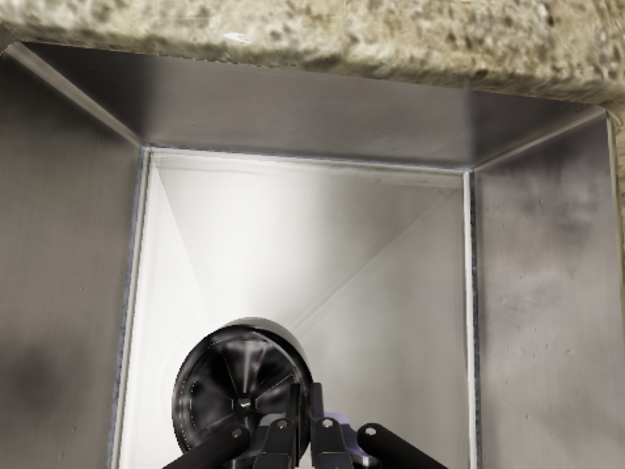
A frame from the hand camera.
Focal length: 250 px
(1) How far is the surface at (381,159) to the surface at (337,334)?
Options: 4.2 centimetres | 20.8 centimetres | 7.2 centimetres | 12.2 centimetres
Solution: 20.8 centimetres
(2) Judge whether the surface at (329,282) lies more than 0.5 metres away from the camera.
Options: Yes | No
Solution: No
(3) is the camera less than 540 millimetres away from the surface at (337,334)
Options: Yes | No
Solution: Yes
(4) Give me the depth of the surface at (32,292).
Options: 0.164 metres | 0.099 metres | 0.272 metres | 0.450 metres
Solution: 0.164 metres
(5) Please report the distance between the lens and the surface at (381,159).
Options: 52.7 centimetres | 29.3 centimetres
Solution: 29.3 centimetres
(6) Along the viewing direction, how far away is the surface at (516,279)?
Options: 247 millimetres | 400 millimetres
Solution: 247 millimetres
